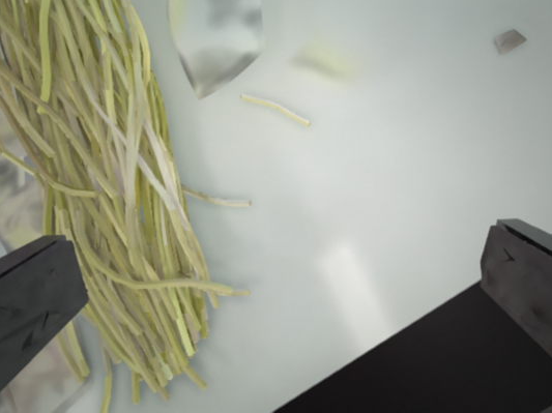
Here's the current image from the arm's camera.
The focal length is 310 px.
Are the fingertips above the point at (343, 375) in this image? Yes.
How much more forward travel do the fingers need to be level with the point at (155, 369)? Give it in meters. Around 0.102 meters forward.
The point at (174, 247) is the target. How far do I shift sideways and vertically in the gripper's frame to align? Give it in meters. To center the point at (174, 247) on the tool axis, the gripper moves 0.080 meters to the left and 0.066 meters down.
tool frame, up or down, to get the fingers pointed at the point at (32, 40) For pointing at the point at (32, 40), the required vertical shift in the end effector's frame is up.
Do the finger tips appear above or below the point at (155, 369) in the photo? The finger tips appear above the point at (155, 369) in the photo.
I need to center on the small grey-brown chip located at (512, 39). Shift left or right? Easy: right.
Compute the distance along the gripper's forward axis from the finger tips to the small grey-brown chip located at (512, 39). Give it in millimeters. Roughly 231 millimeters.
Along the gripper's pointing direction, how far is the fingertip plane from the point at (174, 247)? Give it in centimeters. Approx. 14.2 centimeters.
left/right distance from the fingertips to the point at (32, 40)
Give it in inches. Looks like 6.7 inches to the left.
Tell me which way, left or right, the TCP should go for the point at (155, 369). Pretty sure it's left.
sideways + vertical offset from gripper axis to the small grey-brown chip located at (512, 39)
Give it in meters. The gripper should go 0.189 meters to the right and 0.080 meters up.
